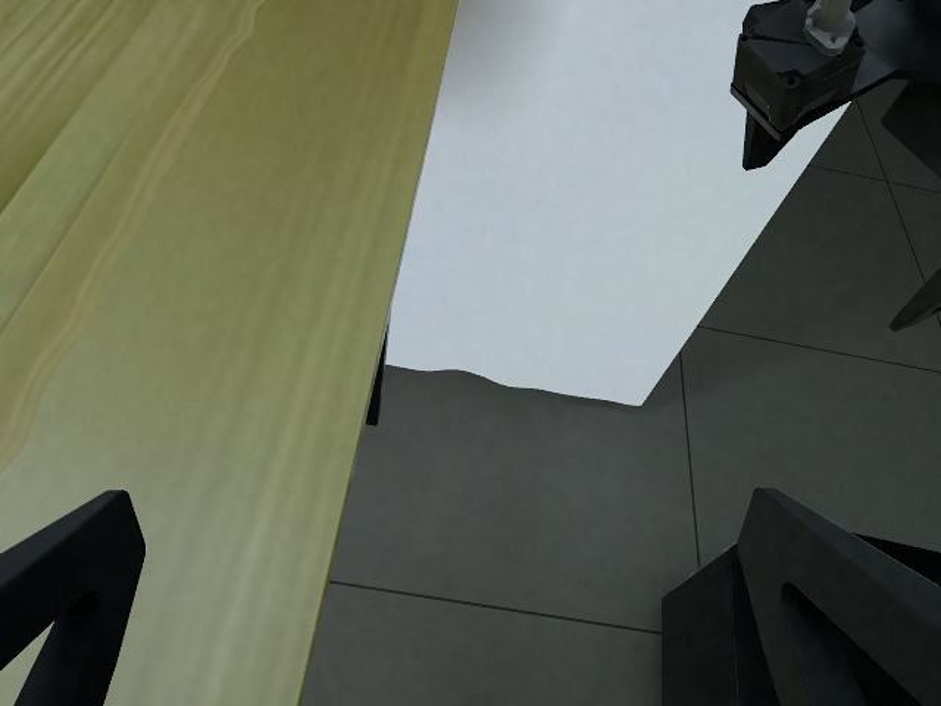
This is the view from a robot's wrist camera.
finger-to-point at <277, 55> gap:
40.7cm.
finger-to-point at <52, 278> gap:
28.3cm.
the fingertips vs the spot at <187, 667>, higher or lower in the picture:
Higher.
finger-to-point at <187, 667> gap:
17.4cm.
